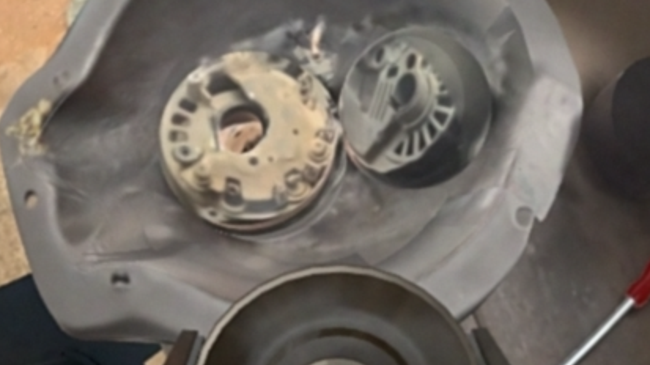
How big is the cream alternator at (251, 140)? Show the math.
Physical size ≈ 11.9 cm
Opposite edges: (251, 51), (251, 240)
Size in pixels = 240 - 51 = 189 px
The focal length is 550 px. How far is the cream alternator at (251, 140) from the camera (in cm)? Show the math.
Distance = focal length × physical size / size in pixels = 550 × 11.9 / 189 = 34.6 cm
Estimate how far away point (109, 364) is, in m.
0.91
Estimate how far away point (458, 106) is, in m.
0.33
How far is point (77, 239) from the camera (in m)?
0.31
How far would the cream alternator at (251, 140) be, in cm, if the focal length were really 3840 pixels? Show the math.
Distance = focal length × physical size / size in pixels = 3840 × 11.9 / 189 = 241.8 cm
